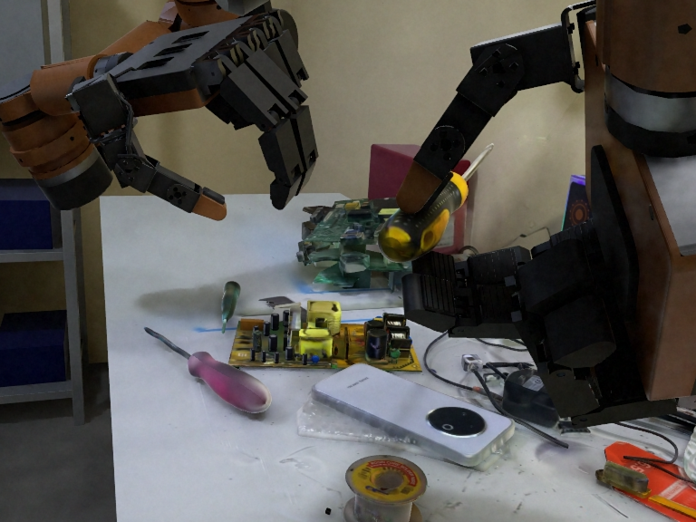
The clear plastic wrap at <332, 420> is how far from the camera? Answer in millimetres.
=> 596 millimeters.
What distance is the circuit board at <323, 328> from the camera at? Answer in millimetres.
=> 744 millimeters.
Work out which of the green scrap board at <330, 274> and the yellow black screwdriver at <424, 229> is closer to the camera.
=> The yellow black screwdriver.
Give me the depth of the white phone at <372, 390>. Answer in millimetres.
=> 633 millimeters.
